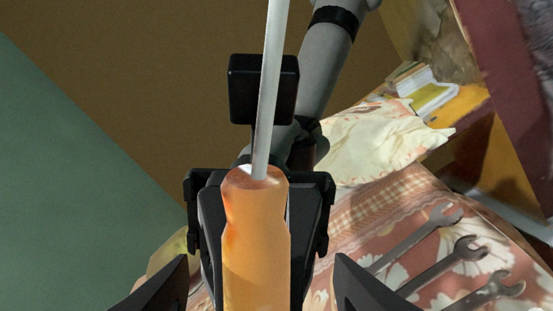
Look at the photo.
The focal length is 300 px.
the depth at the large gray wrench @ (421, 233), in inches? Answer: That's 12.3 in.
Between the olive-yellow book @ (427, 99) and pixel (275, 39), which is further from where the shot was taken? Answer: That's the olive-yellow book @ (427, 99).
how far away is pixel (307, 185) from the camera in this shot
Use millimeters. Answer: Close to 189 mm.
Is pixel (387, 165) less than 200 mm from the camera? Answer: No
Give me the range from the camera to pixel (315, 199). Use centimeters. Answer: Maybe 17.4 cm.
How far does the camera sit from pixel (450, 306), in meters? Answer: Maybe 0.247 m.
